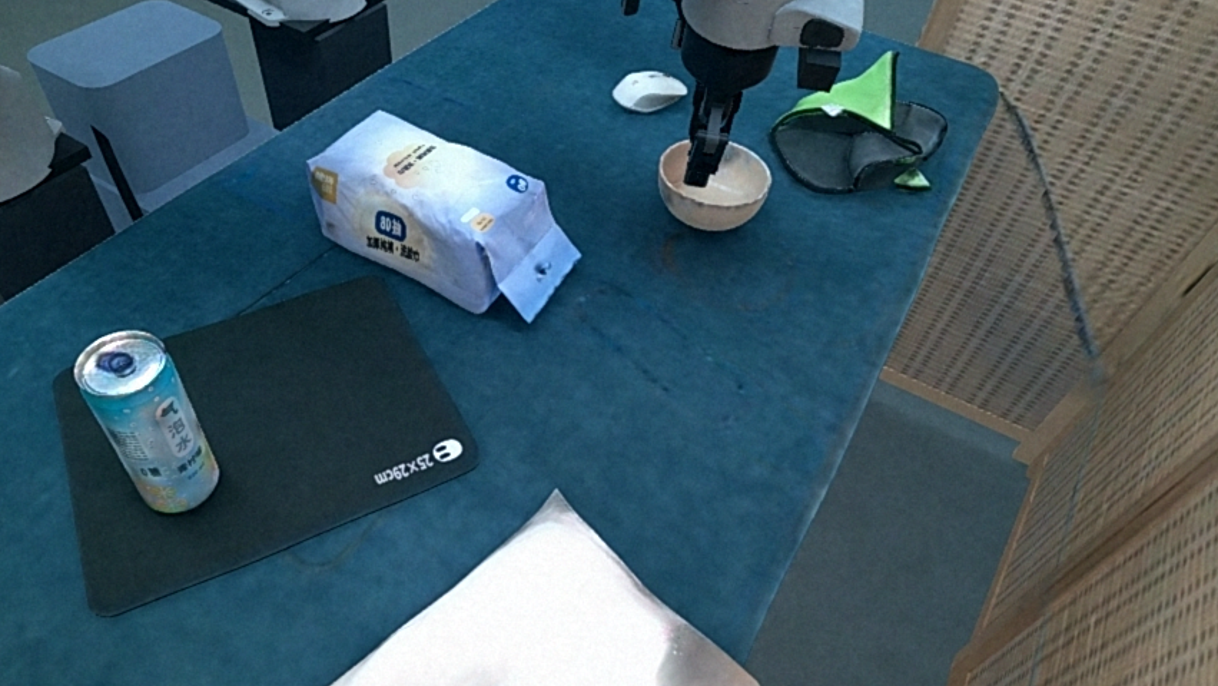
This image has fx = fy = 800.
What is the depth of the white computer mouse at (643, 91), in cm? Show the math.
True span ≈ 9.6 cm
Edges: (614, 91), (686, 91)
Apparent span = 686 - 614 = 72 px
Depth = focal length · true span / apparent span = 800 · 9.6 / 72 = 106.7 cm
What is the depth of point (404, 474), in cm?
63.6
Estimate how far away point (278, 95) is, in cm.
122.4
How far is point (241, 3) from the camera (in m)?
1.12
